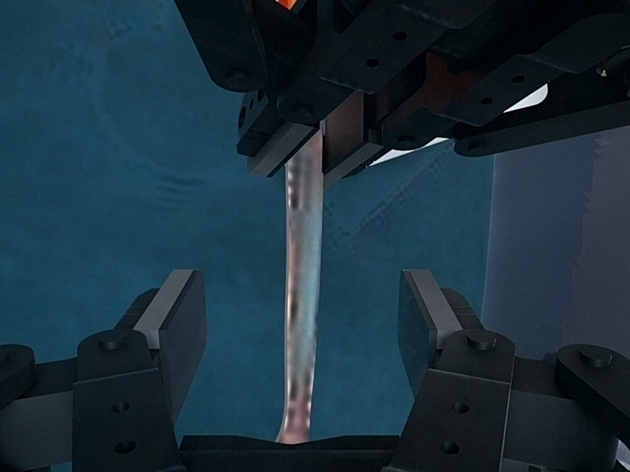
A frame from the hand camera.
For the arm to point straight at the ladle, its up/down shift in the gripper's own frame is 0.010 meters up.
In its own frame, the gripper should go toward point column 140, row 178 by 0.074 meters left and 0.008 meters up.
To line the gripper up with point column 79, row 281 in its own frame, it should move 0.095 meters left and 0.030 meters down.
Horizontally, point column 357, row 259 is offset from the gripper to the right.
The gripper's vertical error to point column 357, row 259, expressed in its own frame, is 0.041 meters down.
